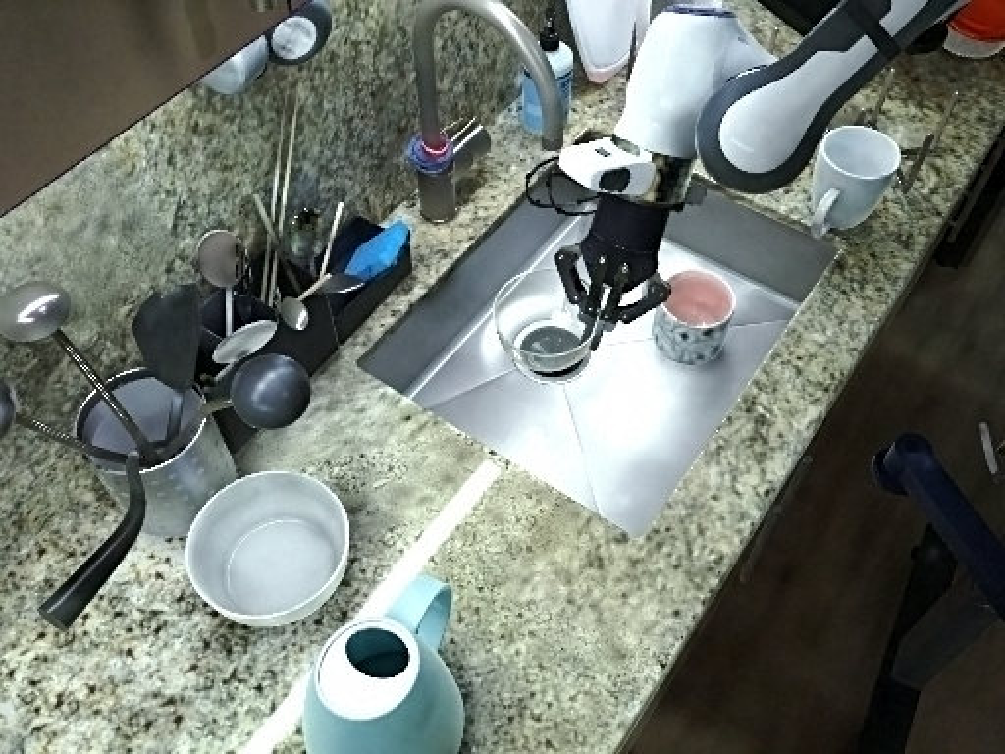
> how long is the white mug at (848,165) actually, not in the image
approximately 0.127 m
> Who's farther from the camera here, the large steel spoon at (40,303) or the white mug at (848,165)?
the white mug
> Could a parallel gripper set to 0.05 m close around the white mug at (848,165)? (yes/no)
no
